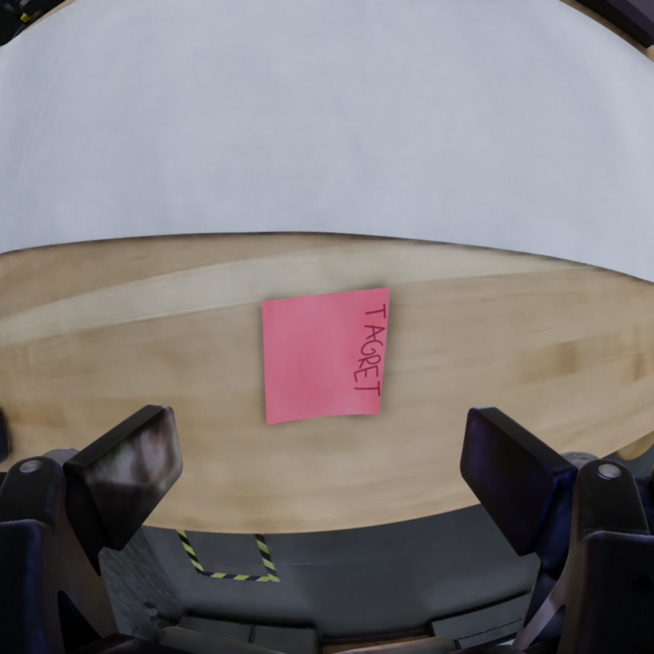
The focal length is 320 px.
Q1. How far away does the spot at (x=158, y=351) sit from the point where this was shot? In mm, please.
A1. 193

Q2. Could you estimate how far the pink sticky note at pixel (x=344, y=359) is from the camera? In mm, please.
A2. 191

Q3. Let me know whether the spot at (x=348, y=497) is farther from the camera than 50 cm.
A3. no

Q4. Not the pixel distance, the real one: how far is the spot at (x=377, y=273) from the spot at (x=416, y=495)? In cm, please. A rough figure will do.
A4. 16

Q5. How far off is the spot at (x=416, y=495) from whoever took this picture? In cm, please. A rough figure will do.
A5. 21

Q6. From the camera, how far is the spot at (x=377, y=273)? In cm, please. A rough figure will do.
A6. 19

